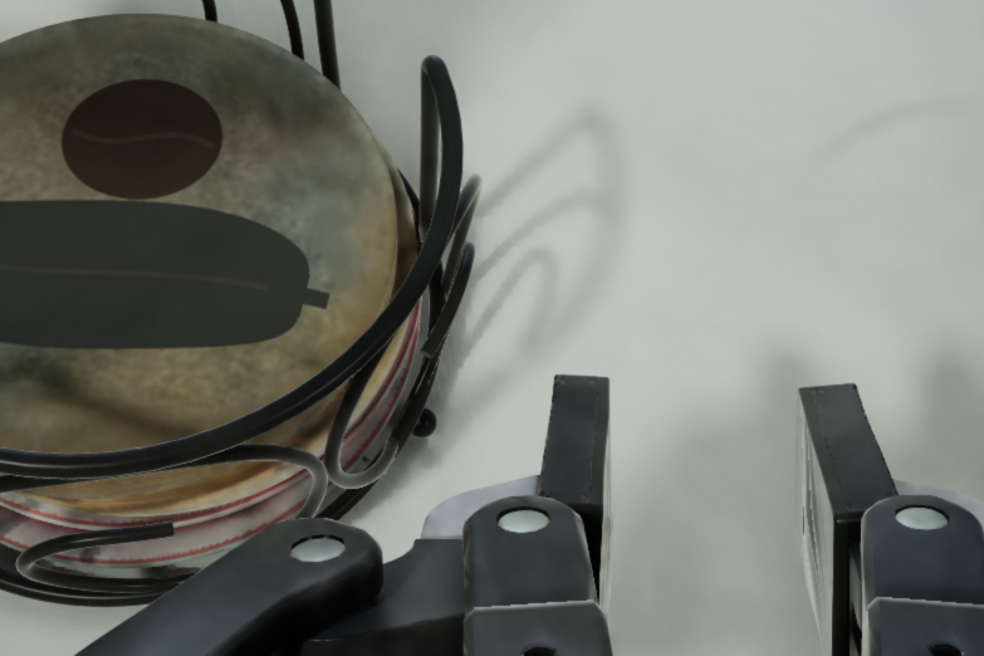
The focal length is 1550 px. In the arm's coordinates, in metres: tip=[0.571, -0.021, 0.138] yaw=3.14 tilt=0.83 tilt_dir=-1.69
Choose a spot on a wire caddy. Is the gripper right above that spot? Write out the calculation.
Wire caddy: pixel (50, 469)
Going straight down, the gripper lands: below the image
Error right in the image ≈ -0.086 m
Error up in the image ≈ 0.003 m
Image right, in the arm's axes = (cos(yaw), sin(yaw)) = (cos(3.14), sin(3.14)) = (-1.000, 0.002)
Image up, in the arm's axes = (-sin(yaw), cos(yaw)) = (-0.002, -1.000)
Move = error right * image right + error up * image up = -0.086 * (-1.000, 0.002) + 0.003 * (-0.002, -1.000) = (0.086, -0.003) m
Target = tip + move = (0.571, -0.021) + (0.086, -0.003) = (0.657, -0.024) m
Length of the move = sqrt(0.086^2 + (-0.003)^2) = 0.086 m
Lined up (within 0.02 m)? 0.086 >= 0.02, so no
